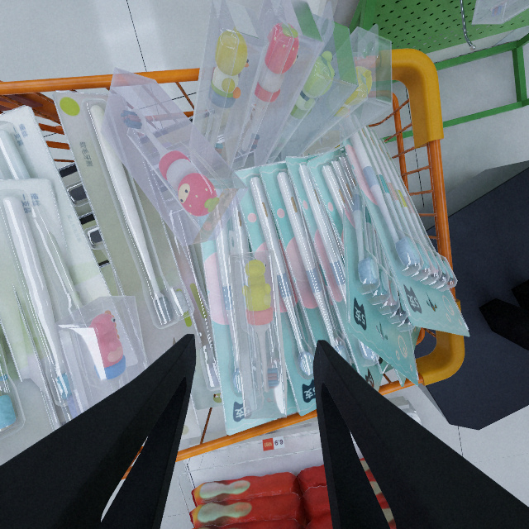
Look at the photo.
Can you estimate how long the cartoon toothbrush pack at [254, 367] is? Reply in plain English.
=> About 12.1 centimetres.
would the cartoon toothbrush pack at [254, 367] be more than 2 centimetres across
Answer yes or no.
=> yes
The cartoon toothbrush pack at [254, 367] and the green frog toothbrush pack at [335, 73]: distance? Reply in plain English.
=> They're about 20.8 centimetres apart.
